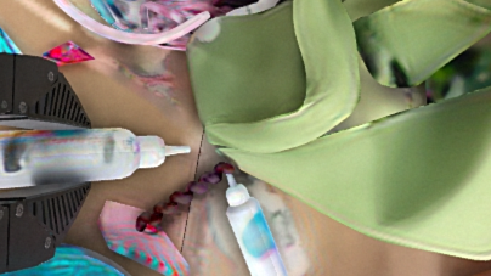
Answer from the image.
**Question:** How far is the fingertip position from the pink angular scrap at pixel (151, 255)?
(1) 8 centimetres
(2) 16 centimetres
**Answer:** 1

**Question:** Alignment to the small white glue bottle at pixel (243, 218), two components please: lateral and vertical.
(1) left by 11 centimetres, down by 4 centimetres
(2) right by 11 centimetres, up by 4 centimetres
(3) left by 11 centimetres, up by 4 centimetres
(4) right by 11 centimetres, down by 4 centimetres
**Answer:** 4

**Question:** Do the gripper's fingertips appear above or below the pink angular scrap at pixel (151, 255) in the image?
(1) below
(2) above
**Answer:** 2

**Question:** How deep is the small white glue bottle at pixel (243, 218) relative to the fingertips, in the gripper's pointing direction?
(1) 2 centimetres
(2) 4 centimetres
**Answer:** 2

